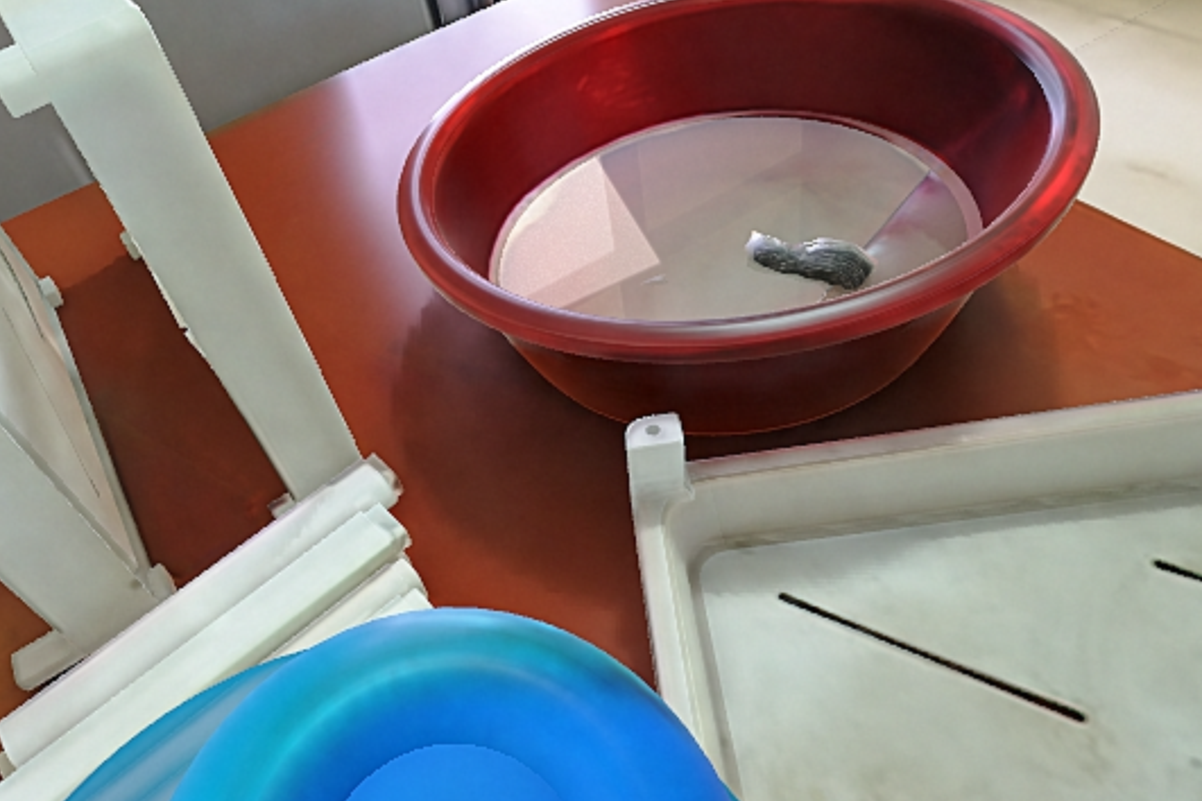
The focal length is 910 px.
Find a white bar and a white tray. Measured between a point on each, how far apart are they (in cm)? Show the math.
White bar: at (263, 548), depth ≈ 48.2 cm
White tray: at (62, 28), depth ≈ 33.7 cm
Gap across the image ≈ 21.6 cm
Depth gap = 48.2 - 33.7 = 14.5 cm
Total distance = sqrt(gap across the image^2 + depth gap^2) = sqrt(21.6^2 + 14.5^2) = 26.0 cm
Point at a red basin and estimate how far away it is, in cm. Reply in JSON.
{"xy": [585, 132], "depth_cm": 66.6}
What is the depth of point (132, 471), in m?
0.601
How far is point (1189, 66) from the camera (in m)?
1.435
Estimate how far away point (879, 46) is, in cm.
59.2
